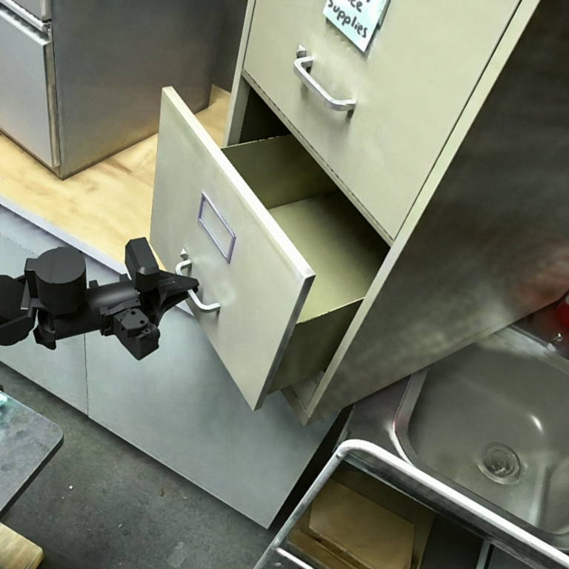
[request] I'd like to know which is nearer the camera: point column 193, row 156 or point column 247, row 111.
[reply] point column 193, row 156
[request] If you stretched a string from point column 247, row 111 straight to point column 76, row 157, how long would it be (inches)? Digits only.
[reply] 19.0
[request] Camera-to-point column 53, row 178 range (inches)? Digits only.
[reply] 48.8
[request] Could you estimate how far point column 75, row 222 is from the camera (inches)? Digits only.
[reply] 46.3
[request] Based on this photo, what's the distance between point column 75, row 222 and point column 193, row 156 (inches)? Digits only.
[reply] 19.5
[request] Please tell me the depth of point column 150, row 81 as seen from the camera. (Unit: inches) Digits only.
[reply] 50.0
[request] Could you estimate how far point column 362, row 244 is from the camera (inches)? Digits only.
[reply] 43.9
